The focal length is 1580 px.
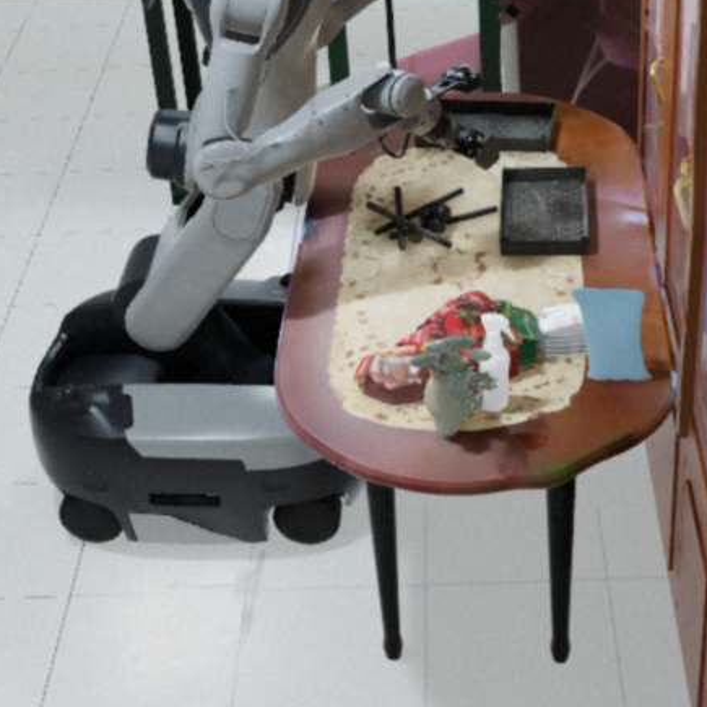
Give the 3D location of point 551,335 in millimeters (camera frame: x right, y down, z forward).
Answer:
(334, -30, 2659)

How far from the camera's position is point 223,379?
10.885ft

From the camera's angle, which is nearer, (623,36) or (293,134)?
(293,134)

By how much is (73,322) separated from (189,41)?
1.399 metres

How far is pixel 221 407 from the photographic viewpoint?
3.185 m

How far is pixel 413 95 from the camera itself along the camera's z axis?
2.630 meters

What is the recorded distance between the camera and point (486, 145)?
2766 millimetres

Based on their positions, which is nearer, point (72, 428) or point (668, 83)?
point (668, 83)

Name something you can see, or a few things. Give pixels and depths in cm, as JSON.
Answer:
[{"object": "vase", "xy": [447, 368], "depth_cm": 246.3}]

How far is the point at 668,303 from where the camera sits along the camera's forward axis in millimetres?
2924

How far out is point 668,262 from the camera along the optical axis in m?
2.940

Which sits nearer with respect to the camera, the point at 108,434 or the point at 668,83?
the point at 668,83

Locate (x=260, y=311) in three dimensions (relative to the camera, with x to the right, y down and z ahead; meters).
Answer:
(-0.204, -0.093, 3.479)

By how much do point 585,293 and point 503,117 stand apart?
96.4 centimetres

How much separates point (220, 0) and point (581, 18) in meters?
1.626

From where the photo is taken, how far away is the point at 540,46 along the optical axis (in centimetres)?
401.4

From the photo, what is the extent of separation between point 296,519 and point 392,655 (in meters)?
0.387

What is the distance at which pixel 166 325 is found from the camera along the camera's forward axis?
3.206 metres
